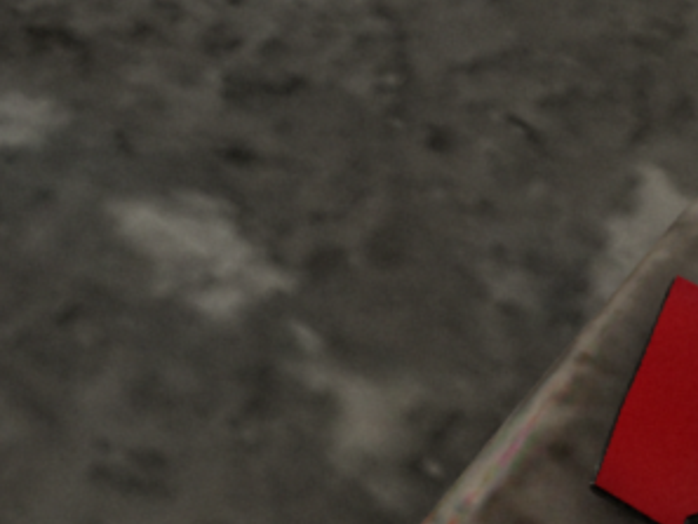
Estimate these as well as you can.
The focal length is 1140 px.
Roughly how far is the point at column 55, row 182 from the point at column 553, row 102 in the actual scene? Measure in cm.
10.5 cm
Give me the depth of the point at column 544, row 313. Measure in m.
0.216 m
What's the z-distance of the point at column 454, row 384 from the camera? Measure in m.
0.206 m
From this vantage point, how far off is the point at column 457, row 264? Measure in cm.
22.2 cm
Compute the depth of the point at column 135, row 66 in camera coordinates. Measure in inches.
9.9 in
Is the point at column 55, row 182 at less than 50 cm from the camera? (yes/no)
Yes
